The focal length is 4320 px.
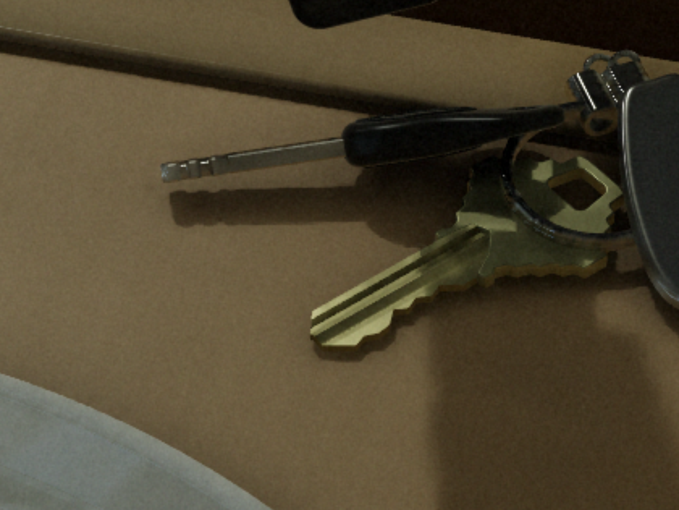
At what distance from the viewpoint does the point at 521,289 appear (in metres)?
0.62

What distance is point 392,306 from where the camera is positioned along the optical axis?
0.61m

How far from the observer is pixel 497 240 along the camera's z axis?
61.8 centimetres

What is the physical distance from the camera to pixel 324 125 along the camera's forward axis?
0.64 meters

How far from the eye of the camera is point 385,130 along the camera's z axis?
24.48 inches

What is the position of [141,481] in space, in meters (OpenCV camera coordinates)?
(-0.026, 0.030, 0.565)

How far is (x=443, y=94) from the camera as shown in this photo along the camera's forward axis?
642 mm

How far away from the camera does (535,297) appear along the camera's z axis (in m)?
0.61

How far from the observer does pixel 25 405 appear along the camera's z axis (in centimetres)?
57.2

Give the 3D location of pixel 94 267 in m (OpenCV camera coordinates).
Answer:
(-0.035, 0.002, 0.621)

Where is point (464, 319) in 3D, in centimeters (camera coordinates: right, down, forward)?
(1.8, 0.9, 61.2)

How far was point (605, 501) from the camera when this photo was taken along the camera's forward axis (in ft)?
1.92
